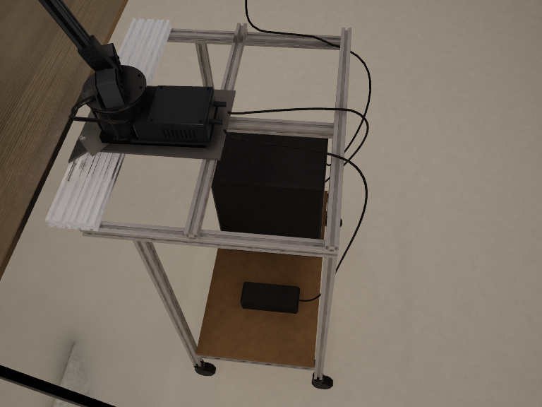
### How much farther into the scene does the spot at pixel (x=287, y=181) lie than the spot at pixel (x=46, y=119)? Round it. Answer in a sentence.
The spot at pixel (x=287, y=181) sits 21 cm further back.

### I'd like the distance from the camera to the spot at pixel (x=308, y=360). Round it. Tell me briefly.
122 cm, roughly.

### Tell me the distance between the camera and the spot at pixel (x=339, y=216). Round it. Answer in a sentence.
The spot at pixel (x=339, y=216) sits about 79 cm away.

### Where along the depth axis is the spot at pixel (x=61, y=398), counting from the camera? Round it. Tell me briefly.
113 cm.

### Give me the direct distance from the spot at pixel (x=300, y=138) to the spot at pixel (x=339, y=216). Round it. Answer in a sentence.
The distance is about 45 cm.

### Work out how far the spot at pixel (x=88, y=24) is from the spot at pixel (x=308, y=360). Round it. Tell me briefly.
Somewhere around 87 cm.

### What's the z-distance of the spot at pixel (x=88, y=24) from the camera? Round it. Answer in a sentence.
It's about 108 cm away.

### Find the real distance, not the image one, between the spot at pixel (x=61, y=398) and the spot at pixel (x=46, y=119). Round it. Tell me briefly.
60 cm or so.

